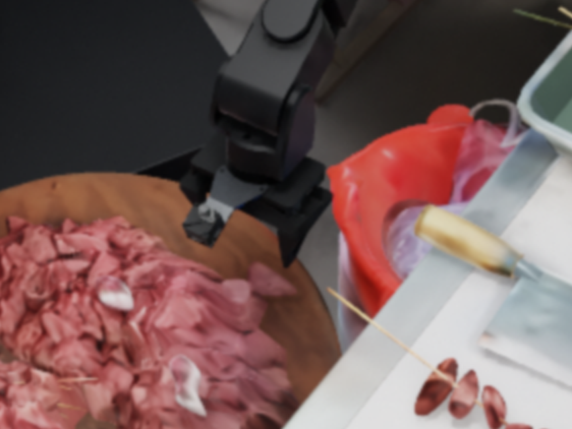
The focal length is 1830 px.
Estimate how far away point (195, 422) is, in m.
1.613
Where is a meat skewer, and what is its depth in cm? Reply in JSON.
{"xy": [445, 380], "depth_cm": 147.4}
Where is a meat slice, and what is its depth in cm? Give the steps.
Location: (278, 284)
Endpoints: (247, 272), (292, 295)
Apparent span = √((292 - 247)² + (295 - 272)²) = 51 px
Real span ≈ 4.9 cm
Distance from the camera = focal length · real span / apparent span = 1830 · 4.9 / 51 = 175.8 cm
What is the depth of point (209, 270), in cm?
174.0
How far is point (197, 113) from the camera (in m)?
2.017
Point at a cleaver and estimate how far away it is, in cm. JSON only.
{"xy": [543, 307], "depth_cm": 153.4}
